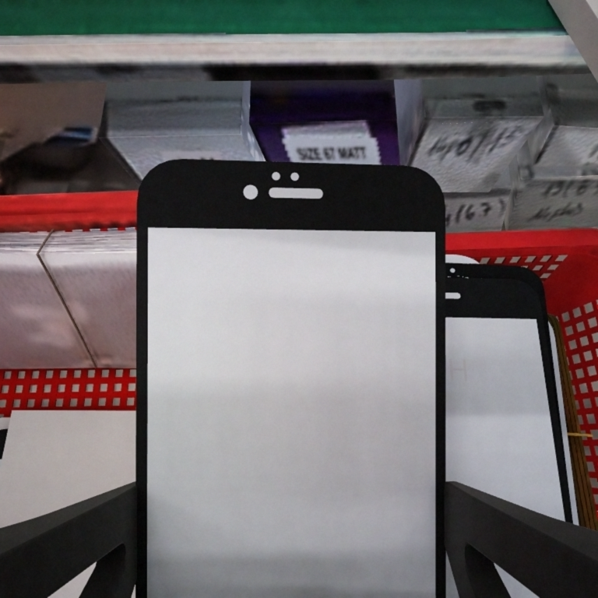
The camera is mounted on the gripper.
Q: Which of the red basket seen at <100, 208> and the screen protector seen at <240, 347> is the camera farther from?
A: red basket
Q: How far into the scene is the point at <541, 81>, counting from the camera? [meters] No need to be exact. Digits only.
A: 0.26
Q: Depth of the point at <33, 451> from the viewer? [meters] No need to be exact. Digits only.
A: 0.24
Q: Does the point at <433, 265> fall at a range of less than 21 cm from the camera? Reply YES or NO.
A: YES.
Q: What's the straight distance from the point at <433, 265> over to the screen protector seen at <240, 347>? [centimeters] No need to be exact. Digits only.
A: 5
